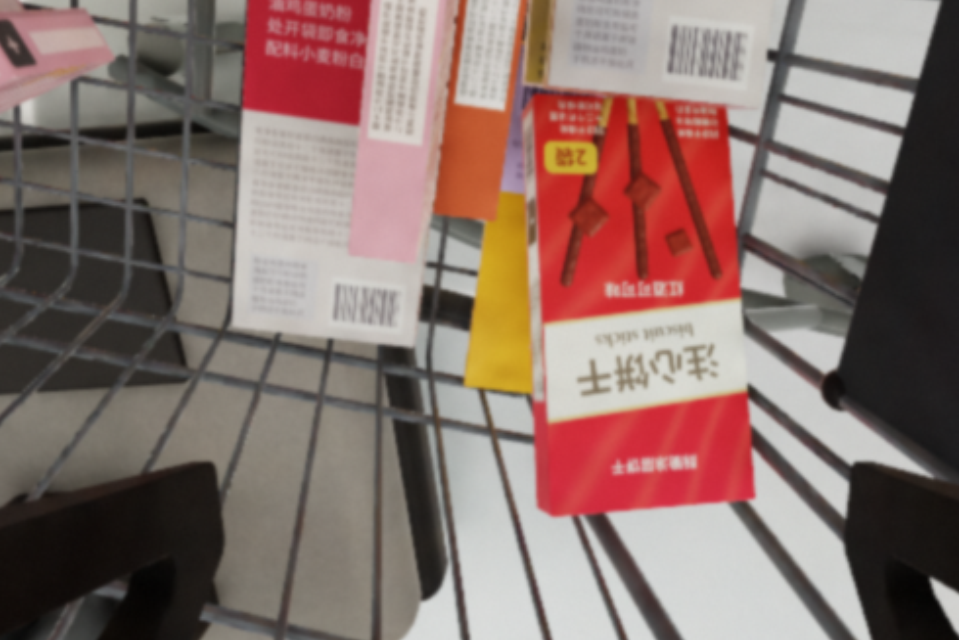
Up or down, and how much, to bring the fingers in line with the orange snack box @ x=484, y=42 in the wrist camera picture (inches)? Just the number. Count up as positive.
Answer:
2.3
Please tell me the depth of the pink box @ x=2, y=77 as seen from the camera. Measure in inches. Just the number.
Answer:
11.0
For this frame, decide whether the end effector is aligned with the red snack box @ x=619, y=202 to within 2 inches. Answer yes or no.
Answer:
Yes
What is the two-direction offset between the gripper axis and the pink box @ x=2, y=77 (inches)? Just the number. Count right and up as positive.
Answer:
-7.1, 1.9
